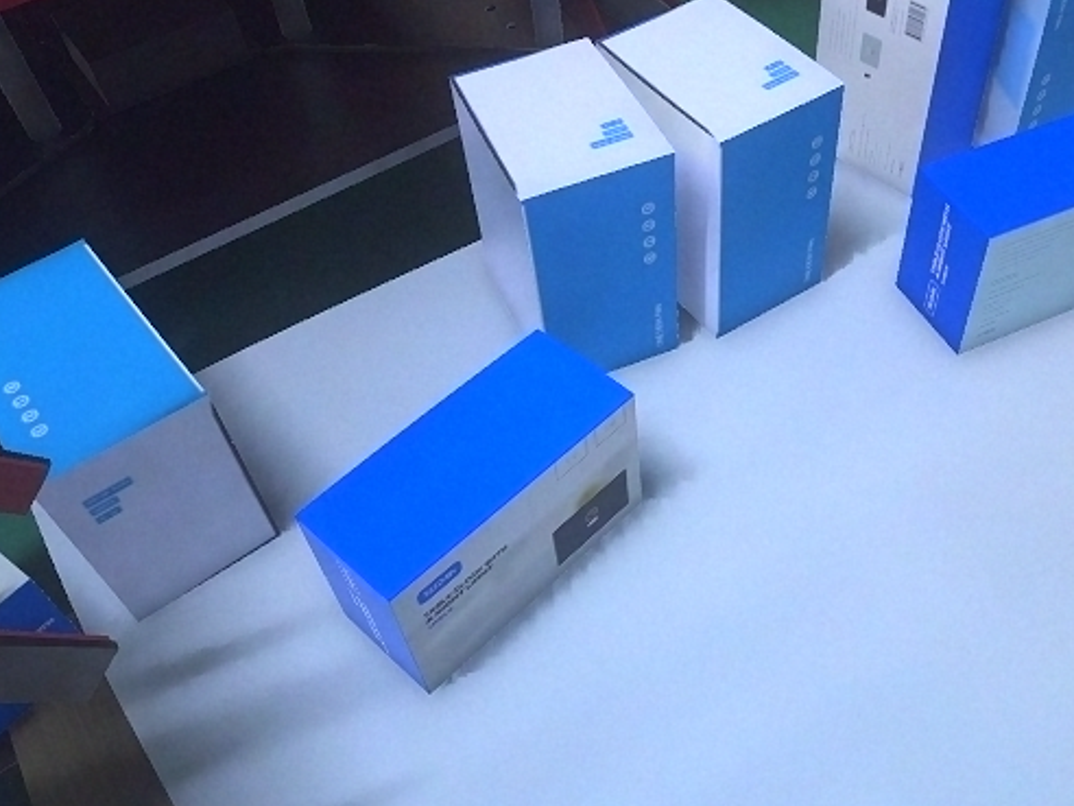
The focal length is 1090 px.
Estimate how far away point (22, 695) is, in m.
0.35
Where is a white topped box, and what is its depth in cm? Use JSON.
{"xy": [588, 278], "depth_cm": 62.4}
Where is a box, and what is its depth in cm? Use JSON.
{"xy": [979, 234], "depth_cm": 62.1}
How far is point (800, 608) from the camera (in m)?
0.58
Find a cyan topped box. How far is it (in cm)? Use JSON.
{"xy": [162, 481], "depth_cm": 54.6}
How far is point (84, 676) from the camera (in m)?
0.36
